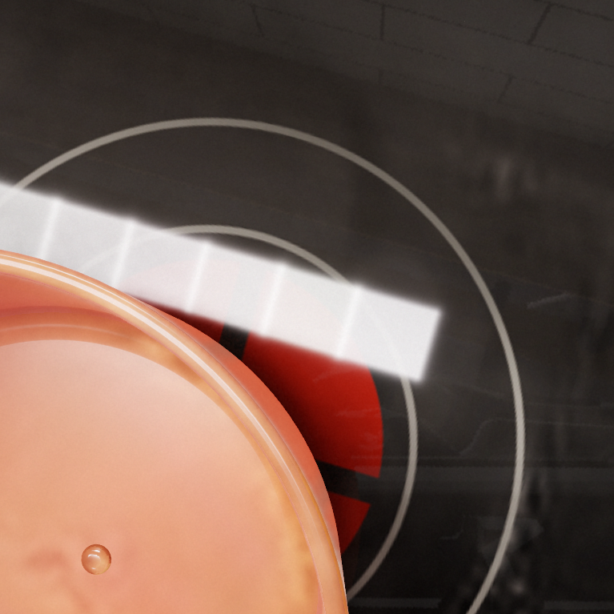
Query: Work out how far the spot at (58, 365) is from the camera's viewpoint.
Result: 13.5 cm
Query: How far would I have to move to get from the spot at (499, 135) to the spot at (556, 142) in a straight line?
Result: 0.8 cm
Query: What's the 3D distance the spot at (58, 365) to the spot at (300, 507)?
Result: 5.5 cm
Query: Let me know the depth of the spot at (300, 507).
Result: 9.2 cm
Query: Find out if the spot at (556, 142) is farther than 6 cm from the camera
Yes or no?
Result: Yes
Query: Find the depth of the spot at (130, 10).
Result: 14.0 cm
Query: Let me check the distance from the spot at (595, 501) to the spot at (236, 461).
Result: 5.0 cm
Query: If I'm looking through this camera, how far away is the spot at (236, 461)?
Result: 13.3 cm
